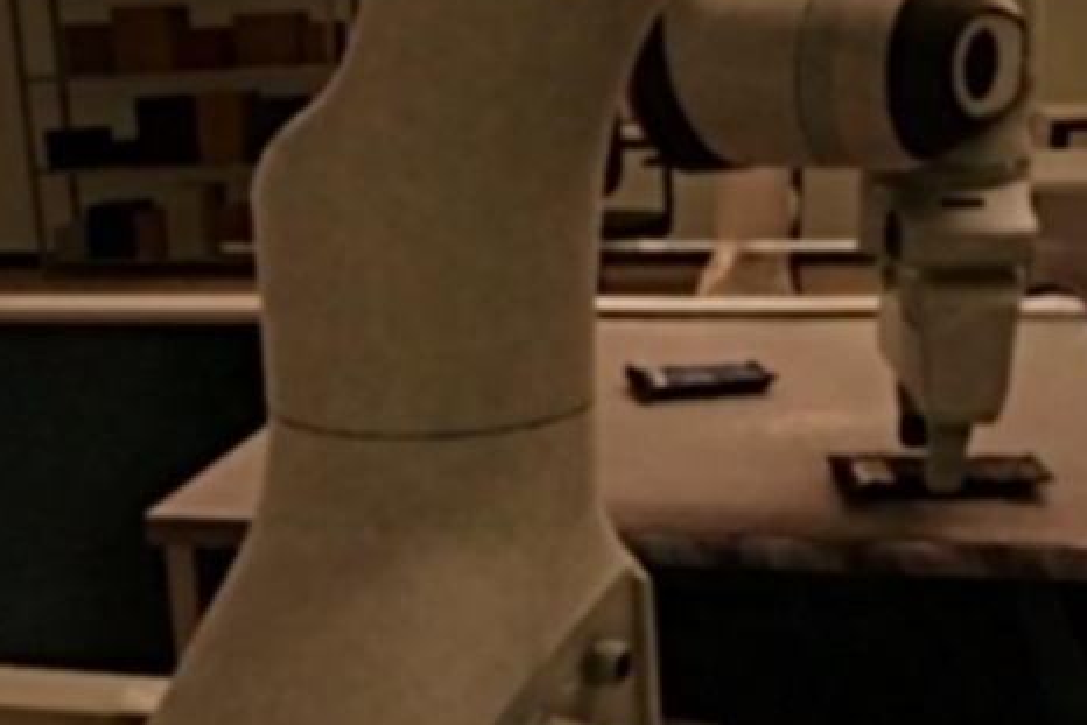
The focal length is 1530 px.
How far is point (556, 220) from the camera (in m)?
0.455
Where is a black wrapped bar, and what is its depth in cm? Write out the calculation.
Pixel: (999, 472)
Opposite edges: (833, 476), (1053, 476)
Size in pixels = 1053 - 833 = 220 px
Physical size ≈ 11.7 cm
Depth = focal length · physical size / size in pixels = 1530 · 11.7 / 220 = 81.4 cm
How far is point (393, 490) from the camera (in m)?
0.466
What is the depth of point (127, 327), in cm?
165.4
